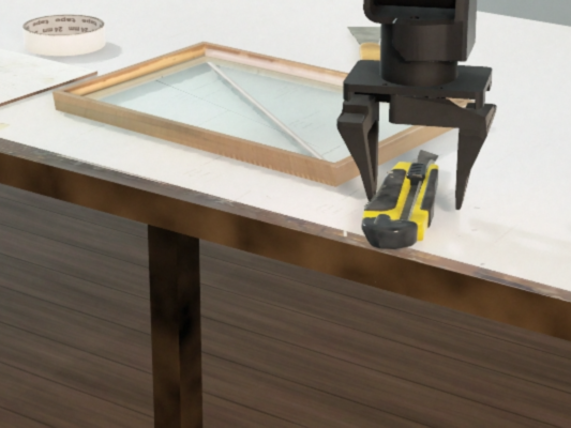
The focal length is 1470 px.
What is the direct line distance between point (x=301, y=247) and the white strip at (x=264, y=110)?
9.9 inches
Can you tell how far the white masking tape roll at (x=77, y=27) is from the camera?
61.9 inches
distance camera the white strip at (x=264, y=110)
51.6 inches
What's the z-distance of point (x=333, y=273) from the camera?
42.6 inches
